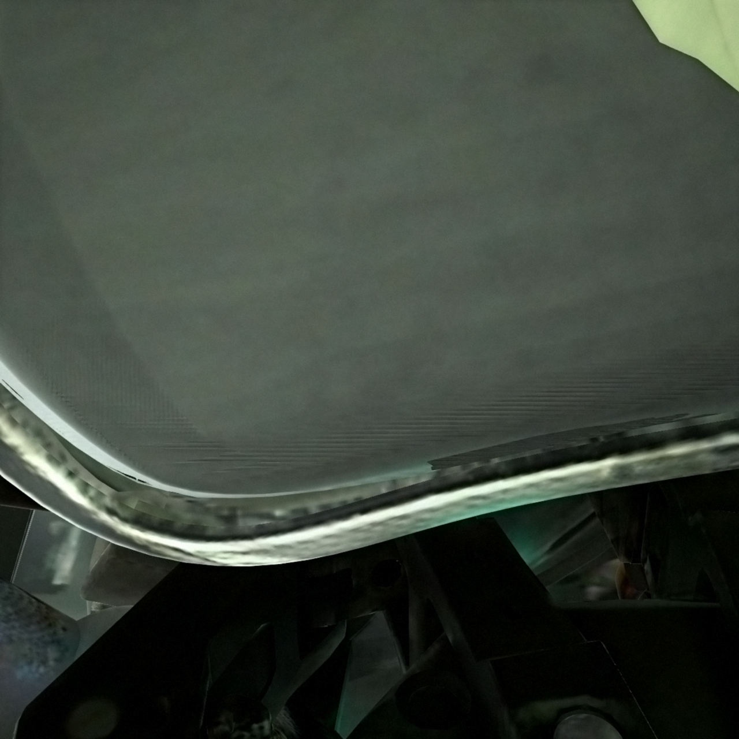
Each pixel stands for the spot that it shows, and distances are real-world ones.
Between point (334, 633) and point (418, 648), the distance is 0.026 m.
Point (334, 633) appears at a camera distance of 0.122 m.
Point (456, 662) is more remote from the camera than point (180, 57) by 0.034 m.
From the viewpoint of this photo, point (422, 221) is 0.049 m away.
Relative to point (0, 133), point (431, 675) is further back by 0.031 m.
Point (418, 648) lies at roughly 0.100 m from the camera.
